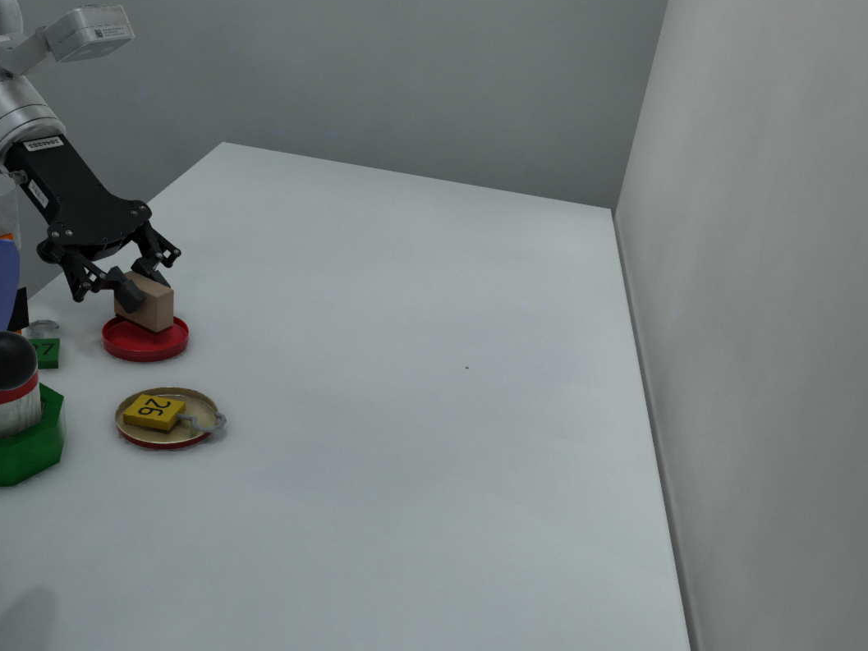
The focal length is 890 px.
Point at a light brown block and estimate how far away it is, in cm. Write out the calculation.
Location: (153, 314)
Endpoints: (137, 325), (157, 282)
Apparent span = √((157 - 137)² + (325 - 282)²) = 47 px
Actual span ≈ 3.7 cm
Depth = focal length · actual span / apparent span = 890 · 3.7 / 47 = 70.1 cm
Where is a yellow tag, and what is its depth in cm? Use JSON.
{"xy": [141, 415], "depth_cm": 58.2}
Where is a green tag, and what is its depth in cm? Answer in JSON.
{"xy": [49, 356], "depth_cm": 63.1}
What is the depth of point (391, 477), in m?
0.578
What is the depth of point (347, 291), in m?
0.809
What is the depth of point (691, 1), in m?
0.867
